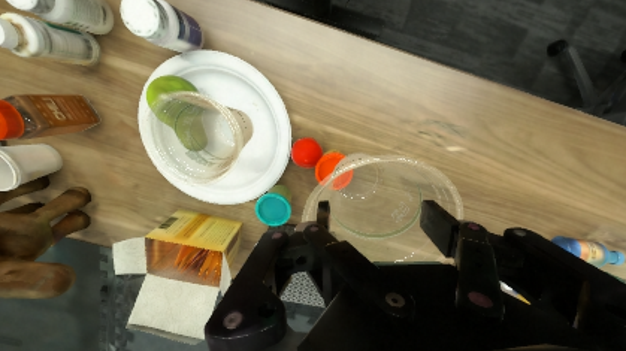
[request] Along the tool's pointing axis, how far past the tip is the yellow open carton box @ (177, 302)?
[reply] 105 mm
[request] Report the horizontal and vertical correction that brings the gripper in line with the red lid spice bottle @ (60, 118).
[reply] left: 376 mm, up: 56 mm
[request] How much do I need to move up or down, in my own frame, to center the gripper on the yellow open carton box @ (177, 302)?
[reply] down: 203 mm
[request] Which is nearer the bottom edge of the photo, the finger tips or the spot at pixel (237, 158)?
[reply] the finger tips
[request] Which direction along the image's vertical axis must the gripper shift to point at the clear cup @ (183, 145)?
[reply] up
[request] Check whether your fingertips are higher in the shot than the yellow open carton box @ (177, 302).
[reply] yes
